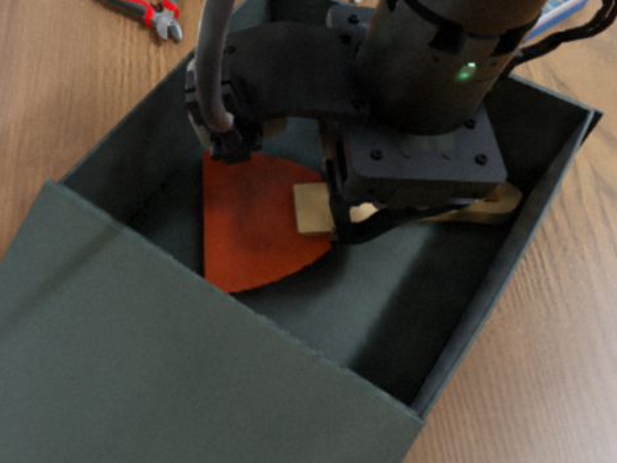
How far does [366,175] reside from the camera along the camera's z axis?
0.252 metres

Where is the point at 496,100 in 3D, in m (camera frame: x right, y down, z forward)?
(0.099, -0.070, 0.347)

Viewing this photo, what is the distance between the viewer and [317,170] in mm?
391

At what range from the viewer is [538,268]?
0.370 metres

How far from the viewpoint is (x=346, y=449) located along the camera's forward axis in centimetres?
24.7

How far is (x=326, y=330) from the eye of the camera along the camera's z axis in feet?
1.119

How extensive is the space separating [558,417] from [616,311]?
0.233 ft

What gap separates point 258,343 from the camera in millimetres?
258

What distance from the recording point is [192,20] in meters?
0.457

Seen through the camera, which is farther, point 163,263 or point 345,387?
point 163,263

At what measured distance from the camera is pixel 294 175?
14.75 inches

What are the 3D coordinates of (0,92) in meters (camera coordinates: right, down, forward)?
(-0.218, -0.099, 0.418)

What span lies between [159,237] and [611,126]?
0.957 ft

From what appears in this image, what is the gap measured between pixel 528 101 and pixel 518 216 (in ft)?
0.234

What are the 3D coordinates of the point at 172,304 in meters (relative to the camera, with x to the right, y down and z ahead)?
(-0.059, 0.032, 0.268)

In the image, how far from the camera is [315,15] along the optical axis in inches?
14.61

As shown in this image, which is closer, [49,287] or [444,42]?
[444,42]

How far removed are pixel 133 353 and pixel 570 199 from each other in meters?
0.273

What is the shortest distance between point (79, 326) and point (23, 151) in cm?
17.6

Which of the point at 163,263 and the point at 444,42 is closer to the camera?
the point at 444,42

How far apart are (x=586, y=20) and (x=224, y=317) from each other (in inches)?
14.09
